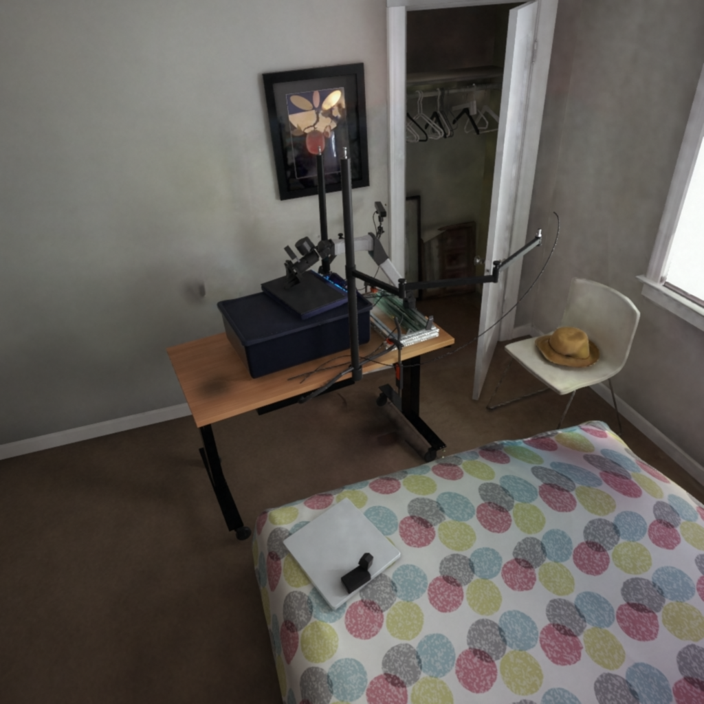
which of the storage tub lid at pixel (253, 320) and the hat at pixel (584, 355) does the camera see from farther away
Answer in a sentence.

Seen from the camera, of the storage tub lid at pixel (253, 320) and the hat at pixel (584, 355) the further one is the hat.

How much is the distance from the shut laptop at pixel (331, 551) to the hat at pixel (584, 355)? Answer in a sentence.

A straight line from the shut laptop at pixel (331, 551) to the hat at pixel (584, 355) would be 1.69 meters long.

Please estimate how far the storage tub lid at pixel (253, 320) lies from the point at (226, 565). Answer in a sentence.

The estimated distance from the point at (226, 565) to the storage tub lid at pixel (253, 320) is 1.13 meters.

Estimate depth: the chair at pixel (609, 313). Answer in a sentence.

The estimated depth of the chair at pixel (609, 313) from the camera is 2.83 meters.

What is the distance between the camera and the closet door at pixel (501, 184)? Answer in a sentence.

The distance from the camera to the closet door at pixel (501, 184) comes out to 2.66 meters.

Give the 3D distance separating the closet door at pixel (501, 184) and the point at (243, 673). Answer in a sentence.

The direct distance between the closet door at pixel (501, 184) and the point at (243, 673) works out to 2.40 meters.

